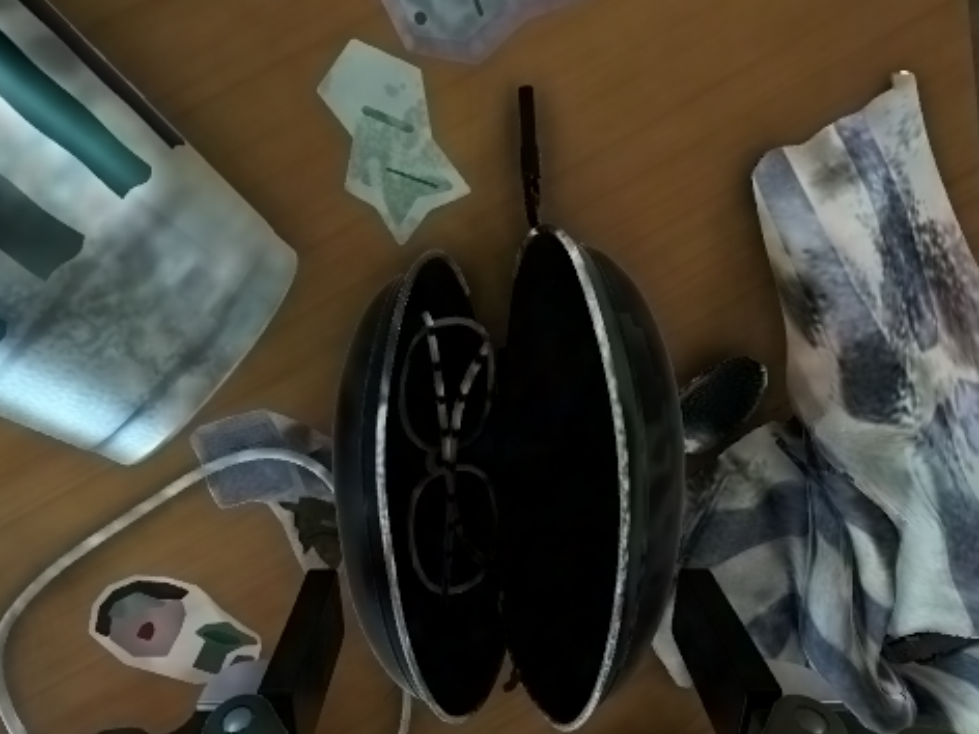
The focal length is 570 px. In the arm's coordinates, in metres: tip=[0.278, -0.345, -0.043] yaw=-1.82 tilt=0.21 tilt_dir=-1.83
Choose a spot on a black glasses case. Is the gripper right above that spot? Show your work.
Black glasses case: pixel (573, 488)
Going straight down, the gripper lands at: (467, 470)
Offset right in the picture ≈ 0.036 m
Offset up in the picture ≈ -0.003 m
Picture right, in the arm's axes = (cos(yaw), sin(yaw)) = (cos(-1.82), sin(-1.82)) = (-0.247, -0.969)
Picture up, in the arm's axes = (-sin(yaw), cos(yaw)) = (0.969, -0.247)
Move = offset right × picture right + offset up × picture up = 0.036 × (-0.247, -0.969) + (-0.003) × (0.969, -0.247) = (-0.012, -0.034) m
New position = tip + move = (0.278, -0.345) + (-0.012, -0.034) = (0.266, -0.379) m
Length of the move = √((-0.012)² + (-0.034)²) = 0.036 m
Lined up (within 0.02 m)? 0.036 ≥ 0.02, so no
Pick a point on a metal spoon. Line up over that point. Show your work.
Metal spoon: pixel (726, 392)
Going straight down, the gripper lands at: (467, 470)
Offset right in the picture ≈ 0.102 m
Offset up in the picture ≈ 0.022 m
Picture right, in the arm's axes = (cos(yaw), sin(yaw)) = (cos(-1.82), sin(-1.82)) = (-0.247, -0.969)
Picture up, in the arm's axes = (-sin(yaw), cos(yaw)) = (0.969, -0.247)
Move = offset right × picture right + offset up × picture up = 0.102 × (-0.247, -0.969) + 0.022 × (0.969, -0.247) = (-0.004, -0.104) m
New position = tip + move = (0.278, -0.345) + (-0.004, -0.104) = (0.274, -0.449) m
Length of the move = √((-0.004)² + (-0.104)²) = 0.104 m
Already lined up (within 0.02 m)? 0.104 ≥ 0.02, so no
